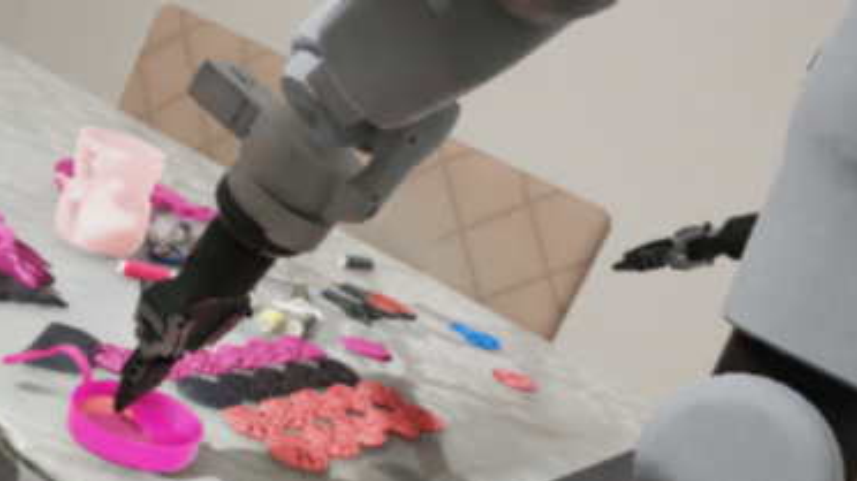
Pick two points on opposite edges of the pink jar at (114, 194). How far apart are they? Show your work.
Physical size ≈ 8.6 cm
Edge pixels: (66, 182), (149, 204)
Apparent size = √((149 - 66)² + (204 - 182)²) = 86 px
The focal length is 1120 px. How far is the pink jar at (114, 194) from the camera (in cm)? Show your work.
Depth = focal length · physical size / apparent size = 1120 · 8.6 / 86 = 112.0 cm
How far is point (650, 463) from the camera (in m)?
0.805
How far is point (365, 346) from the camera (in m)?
1.172
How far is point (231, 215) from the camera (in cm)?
69.1
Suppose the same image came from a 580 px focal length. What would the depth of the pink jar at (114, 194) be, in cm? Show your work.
Depth = focal length · physical size / apparent size = 580 · 8.6 / 86 = 58.0 cm
